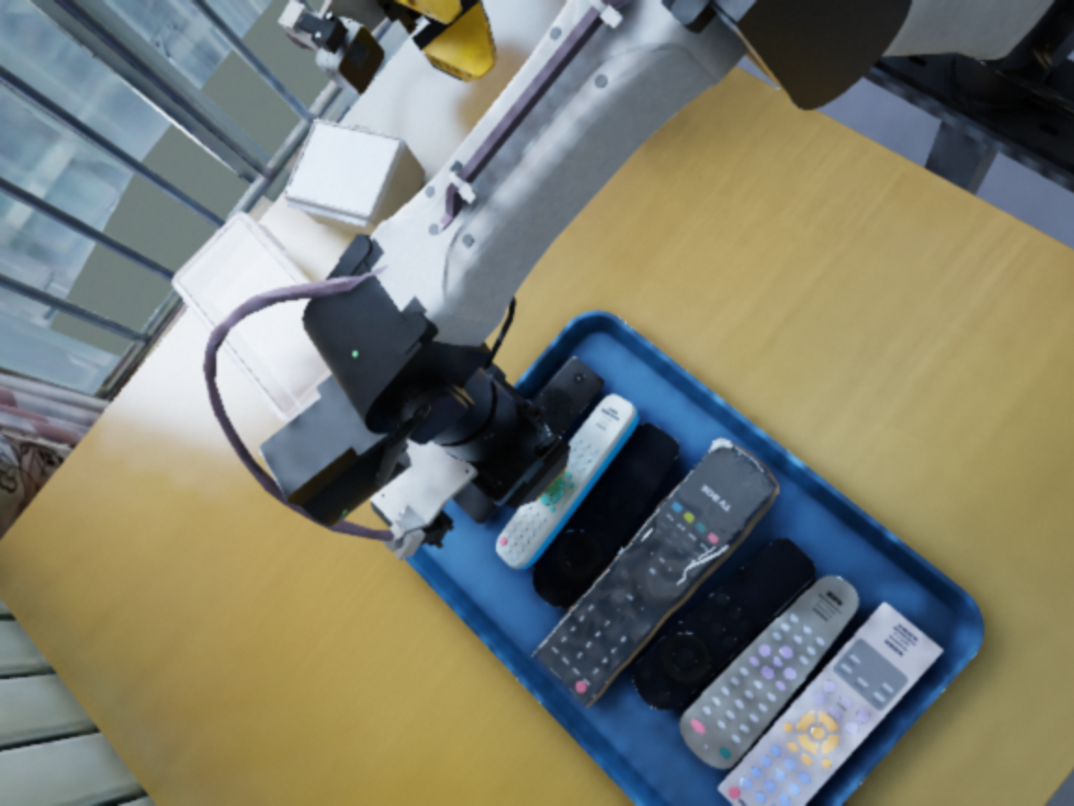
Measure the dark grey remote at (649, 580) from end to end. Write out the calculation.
Real size ≈ 21.8 cm
Edge pixels: (559, 684), (756, 458)
Size in the image = √((756 − 559)² + (684 − 458)²) = 300 px
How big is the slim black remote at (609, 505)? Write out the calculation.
Real size ≈ 15.6 cm
Edge pixels: (546, 600), (661, 429)
Size in the image = √((661 − 546)² + (600 − 429)²) = 206 px
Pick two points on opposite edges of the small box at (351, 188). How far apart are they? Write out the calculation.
Real size ≈ 9.5 cm
Edge pixels: (336, 227), (375, 130)
Size in the image = √((375 − 336)² + (227 − 130)²) = 105 px
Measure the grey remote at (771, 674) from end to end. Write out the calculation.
Real size ≈ 15.7 cm
Edge pixels: (693, 753), (855, 591)
Size in the image = √((855 − 693)² + (753 − 591)²) = 229 px
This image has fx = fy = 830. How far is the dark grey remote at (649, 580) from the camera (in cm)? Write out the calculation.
Distance from the camera = focal length × real size ÷ size in the image = 830 × 21.8 ÷ 300 = 60.3 cm
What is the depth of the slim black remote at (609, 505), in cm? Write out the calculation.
Distance from the camera = focal length × real size ÷ size in the image = 830 × 15.6 ÷ 206 = 62.9 cm
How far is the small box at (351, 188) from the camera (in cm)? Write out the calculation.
Distance from the camera = focal length × real size ÷ size in the image = 830 × 9.5 ÷ 105 = 75.1 cm
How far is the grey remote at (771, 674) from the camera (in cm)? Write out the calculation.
Distance from the camera = focal length × real size ÷ size in the image = 830 × 15.7 ÷ 229 = 56.9 cm
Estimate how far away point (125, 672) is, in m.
0.729
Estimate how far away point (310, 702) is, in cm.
67.6
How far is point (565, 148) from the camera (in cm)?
33.9
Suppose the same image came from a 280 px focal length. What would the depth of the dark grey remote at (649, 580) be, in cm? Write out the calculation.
Distance from the camera = focal length × real size ÷ size in the image = 280 × 21.8 ÷ 300 = 20.3 cm
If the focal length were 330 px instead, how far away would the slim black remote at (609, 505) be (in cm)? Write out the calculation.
Distance from the camera = focal length × real size ÷ size in the image = 330 × 15.6 ÷ 206 = 25.0 cm
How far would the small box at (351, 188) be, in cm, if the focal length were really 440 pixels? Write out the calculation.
Distance from the camera = focal length × real size ÷ size in the image = 440 × 9.5 ÷ 105 = 39.8 cm
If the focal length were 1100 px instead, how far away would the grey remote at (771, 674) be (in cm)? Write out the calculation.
Distance from the camera = focal length × real size ÷ size in the image = 1100 × 15.7 ÷ 229 = 75.4 cm
